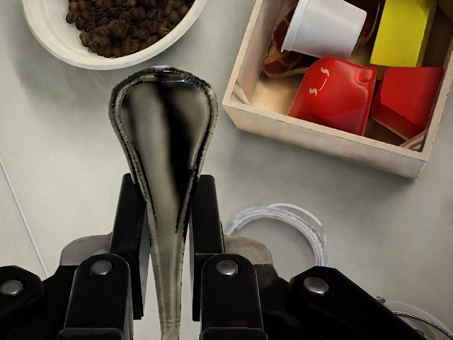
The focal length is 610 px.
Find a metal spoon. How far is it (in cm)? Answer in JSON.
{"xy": [176, 144], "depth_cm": 14.3}
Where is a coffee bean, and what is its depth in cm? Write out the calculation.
Location: (91, 13)
Endpoints: (66, 16), (106, 16)
Apparent span = 106 − 66 = 40 px
True span ≈ 3.3 cm
Distance = focal length × true span / apparent span = 610 × 3.3 / 40 = 50.3 cm
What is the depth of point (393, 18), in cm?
40.6
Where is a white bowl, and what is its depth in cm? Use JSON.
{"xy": [37, 14], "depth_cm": 46.2}
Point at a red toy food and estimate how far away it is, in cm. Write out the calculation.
Location: (400, 86)
Endpoints: (393, 131), (414, 67)
Apparent span = √((414 − 393)² + (131 − 67)²) = 67 px
True span ≈ 4.4 cm
Distance = focal length × true span / apparent span = 610 × 4.4 / 67 = 40.1 cm
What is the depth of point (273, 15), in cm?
44.1
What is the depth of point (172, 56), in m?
0.480
